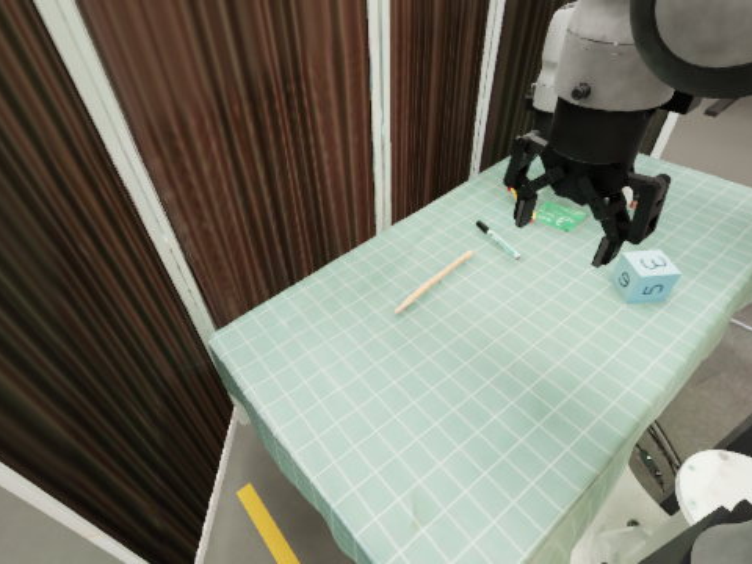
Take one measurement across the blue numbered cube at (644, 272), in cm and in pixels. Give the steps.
Actual size ≈ 9.3 cm
Edges: (643, 250), (647, 302)
Size in the image = sqrt((647 - 643)^2 + (302 - 250)^2) = 52 px
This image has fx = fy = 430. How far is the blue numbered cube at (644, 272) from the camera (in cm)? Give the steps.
Depth = focal length * actual size / size in the image = 430 * 9.3 / 52 = 76.9 cm
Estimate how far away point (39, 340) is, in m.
0.622
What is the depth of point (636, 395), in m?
0.654
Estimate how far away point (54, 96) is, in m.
0.664
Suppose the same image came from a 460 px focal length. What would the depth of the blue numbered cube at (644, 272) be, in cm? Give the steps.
Depth = focal length * actual size / size in the image = 460 * 9.3 / 52 = 82.3 cm
